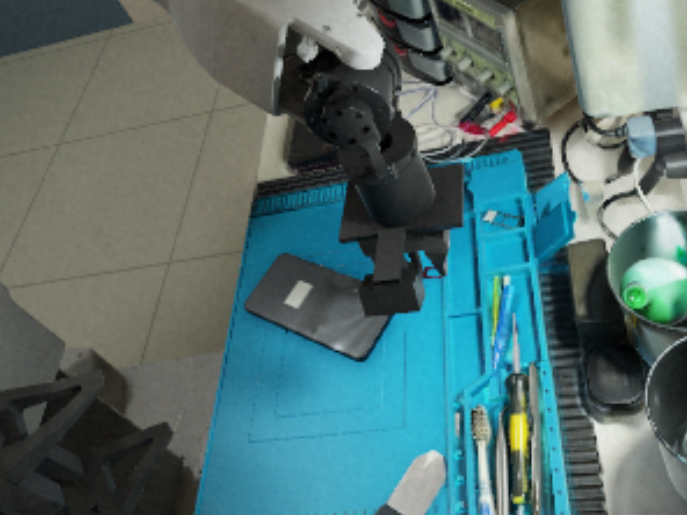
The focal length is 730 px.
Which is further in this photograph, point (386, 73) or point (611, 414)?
point (611, 414)

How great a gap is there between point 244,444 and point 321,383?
0.280ft

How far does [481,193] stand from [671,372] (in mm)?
285

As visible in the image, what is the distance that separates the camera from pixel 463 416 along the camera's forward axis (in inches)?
24.66

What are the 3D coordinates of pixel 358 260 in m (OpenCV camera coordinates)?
(0.017, 0.001, 0.759)

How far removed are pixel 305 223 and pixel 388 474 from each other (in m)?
0.299

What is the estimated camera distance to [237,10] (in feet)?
1.601

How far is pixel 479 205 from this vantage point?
0.732 meters

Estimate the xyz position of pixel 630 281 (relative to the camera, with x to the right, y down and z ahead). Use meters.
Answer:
(0.212, 0.016, 0.534)

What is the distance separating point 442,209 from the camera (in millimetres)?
574

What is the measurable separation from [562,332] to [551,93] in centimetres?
26.5

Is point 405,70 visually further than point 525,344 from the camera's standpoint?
Yes

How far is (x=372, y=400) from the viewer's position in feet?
2.181

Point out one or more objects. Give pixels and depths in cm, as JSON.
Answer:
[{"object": "dark phone", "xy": [323, 302], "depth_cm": 73.2}]

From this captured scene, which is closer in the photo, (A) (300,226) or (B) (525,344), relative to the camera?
(B) (525,344)

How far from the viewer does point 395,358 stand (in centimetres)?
68.0

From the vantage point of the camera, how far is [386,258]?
54.4cm

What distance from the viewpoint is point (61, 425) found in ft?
1.677
